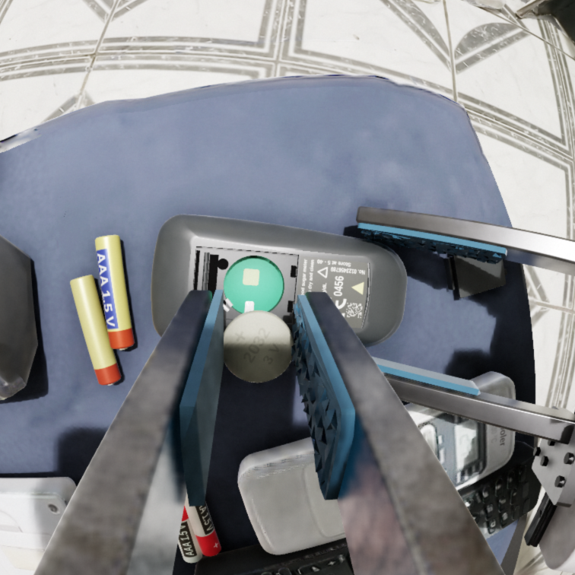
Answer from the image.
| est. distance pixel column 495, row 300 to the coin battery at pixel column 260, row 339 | 12.6 centimetres. |
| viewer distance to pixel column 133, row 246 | 13.4 centimetres. |
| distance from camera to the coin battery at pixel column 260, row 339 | 9.7 centimetres. |
